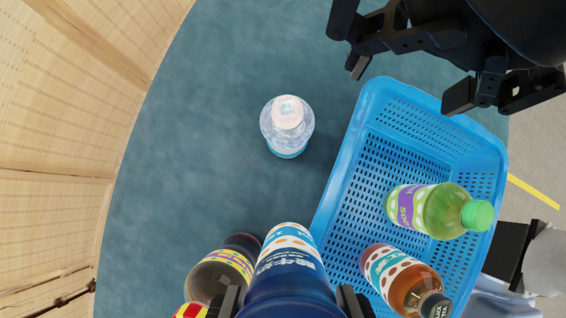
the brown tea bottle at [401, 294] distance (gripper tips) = 169 mm
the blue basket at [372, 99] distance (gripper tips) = 274 mm
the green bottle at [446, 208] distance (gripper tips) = 189 mm
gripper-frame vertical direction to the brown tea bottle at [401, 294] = down
